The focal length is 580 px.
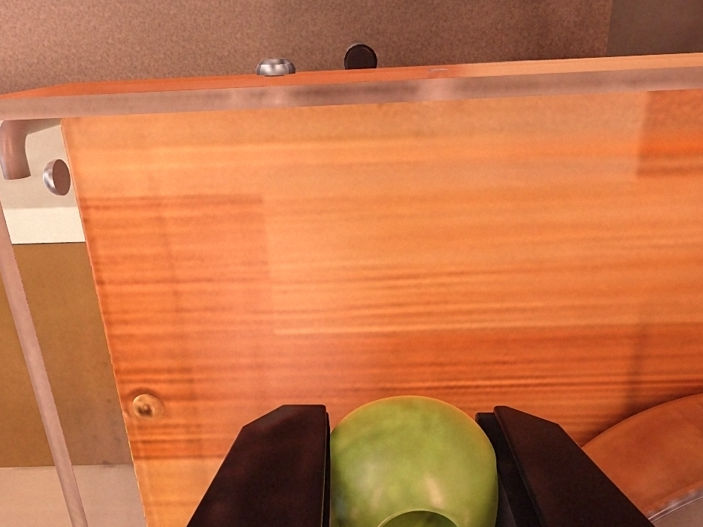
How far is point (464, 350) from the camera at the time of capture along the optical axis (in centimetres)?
11.9

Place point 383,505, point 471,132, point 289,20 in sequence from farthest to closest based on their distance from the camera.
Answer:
point 289,20 → point 471,132 → point 383,505

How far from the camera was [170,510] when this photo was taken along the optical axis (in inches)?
5.30

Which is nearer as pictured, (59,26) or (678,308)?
(678,308)

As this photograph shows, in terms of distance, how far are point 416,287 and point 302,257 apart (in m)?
0.023

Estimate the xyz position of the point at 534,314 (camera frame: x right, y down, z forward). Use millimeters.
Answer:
(37, 10, 116)

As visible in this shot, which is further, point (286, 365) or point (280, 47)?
point (280, 47)

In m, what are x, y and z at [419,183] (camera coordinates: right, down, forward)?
(0.012, -0.015, 0.106)

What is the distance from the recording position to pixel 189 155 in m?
0.105

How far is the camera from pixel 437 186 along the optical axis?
10.7 cm

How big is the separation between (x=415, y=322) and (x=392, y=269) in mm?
12

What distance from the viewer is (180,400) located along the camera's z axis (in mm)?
124

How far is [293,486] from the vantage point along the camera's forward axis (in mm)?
65

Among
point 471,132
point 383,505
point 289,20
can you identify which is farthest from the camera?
point 289,20

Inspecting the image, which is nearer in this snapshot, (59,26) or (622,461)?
(622,461)

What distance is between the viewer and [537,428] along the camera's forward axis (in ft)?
0.253

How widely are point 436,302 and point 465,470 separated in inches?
2.00

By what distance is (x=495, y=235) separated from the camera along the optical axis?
0.110m

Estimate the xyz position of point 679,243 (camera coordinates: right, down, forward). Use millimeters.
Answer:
(62, -4, 111)

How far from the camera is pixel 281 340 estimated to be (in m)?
0.118

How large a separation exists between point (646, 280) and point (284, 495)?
3.33 inches
